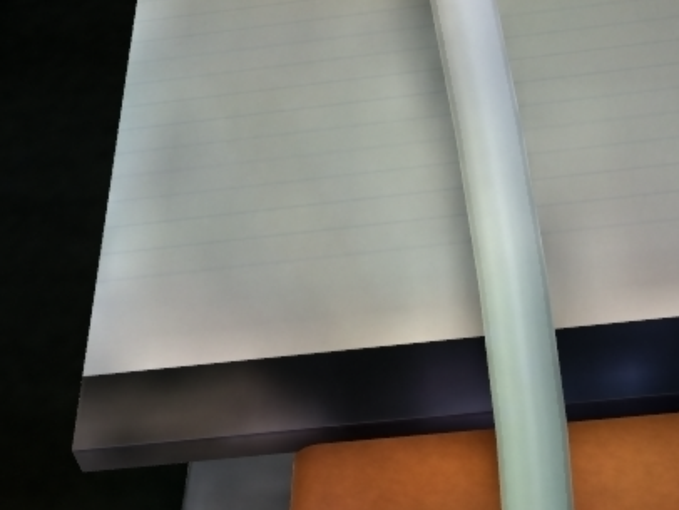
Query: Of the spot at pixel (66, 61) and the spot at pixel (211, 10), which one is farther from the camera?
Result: spot at pixel (66, 61)
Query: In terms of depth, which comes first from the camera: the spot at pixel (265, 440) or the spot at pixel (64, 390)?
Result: spot at pixel (265, 440)
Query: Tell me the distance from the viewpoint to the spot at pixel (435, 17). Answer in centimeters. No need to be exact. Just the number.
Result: 25
